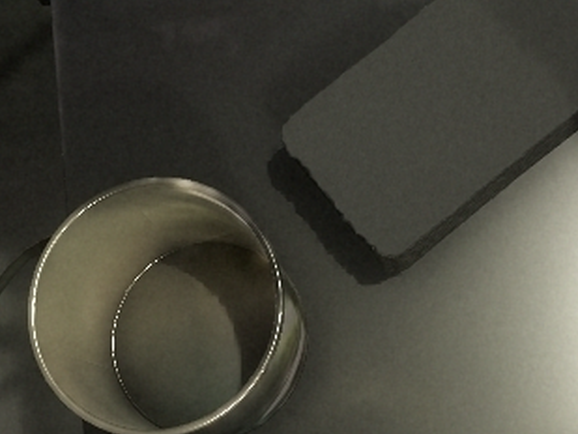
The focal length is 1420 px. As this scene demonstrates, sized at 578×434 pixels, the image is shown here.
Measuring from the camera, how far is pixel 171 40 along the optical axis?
17.44 inches

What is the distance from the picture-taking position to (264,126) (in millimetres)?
433

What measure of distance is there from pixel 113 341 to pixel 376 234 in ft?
0.29

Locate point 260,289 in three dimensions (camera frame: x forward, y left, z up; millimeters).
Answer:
(418, 8, -21)

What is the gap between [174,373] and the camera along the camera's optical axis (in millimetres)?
416

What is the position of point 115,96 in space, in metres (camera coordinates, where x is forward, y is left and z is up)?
(0.442, 0.055, 0.038)

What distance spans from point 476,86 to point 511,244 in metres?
0.05

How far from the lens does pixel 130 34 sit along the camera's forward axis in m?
0.45

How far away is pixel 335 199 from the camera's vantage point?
0.39 meters

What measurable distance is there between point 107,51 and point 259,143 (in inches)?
2.30

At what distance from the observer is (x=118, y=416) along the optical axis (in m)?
0.38

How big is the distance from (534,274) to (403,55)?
0.243 ft

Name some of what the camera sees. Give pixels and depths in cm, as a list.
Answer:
- dark grey block [461, 53]: 39.8 cm
- metal cup [186, 348]: 41.7 cm

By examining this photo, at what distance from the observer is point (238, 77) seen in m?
0.44

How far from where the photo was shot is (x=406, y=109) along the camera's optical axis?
0.40m
